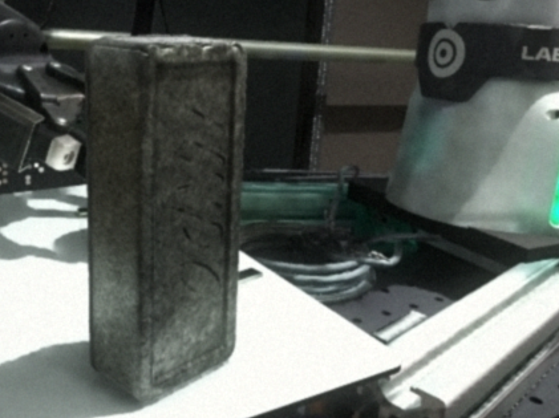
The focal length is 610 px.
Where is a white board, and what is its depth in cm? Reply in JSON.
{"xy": [3, 378], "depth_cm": 23.0}
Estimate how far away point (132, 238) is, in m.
0.20
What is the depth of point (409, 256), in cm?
49.8
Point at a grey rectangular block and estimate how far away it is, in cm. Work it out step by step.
Pixel: (157, 116)
Edges: (165, 34), (165, 392)
Span in pixels = 392 - 34 = 358 px
Real span ≈ 12.7 cm
Distance from the camera = focal length * real span / span in pixels = 610 * 12.7 / 358 = 21.6 cm
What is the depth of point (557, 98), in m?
0.41
